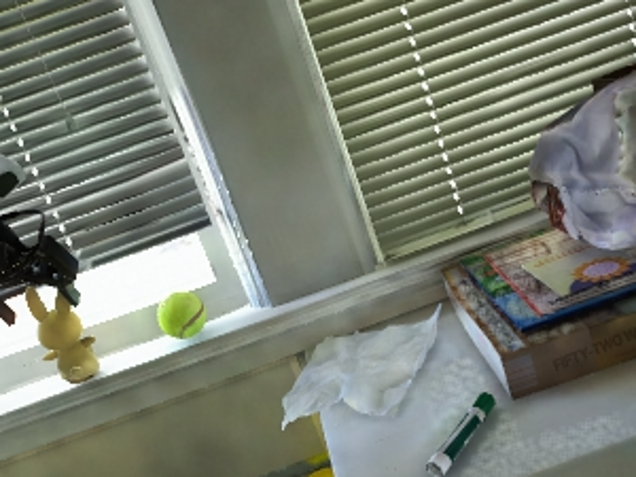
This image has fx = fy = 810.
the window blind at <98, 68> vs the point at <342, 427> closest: the point at <342, 427>
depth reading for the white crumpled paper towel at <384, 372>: 933 millimetres
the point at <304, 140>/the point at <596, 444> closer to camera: the point at <596, 444>
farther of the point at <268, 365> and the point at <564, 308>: the point at <268, 365>
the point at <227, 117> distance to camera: 1031 millimetres
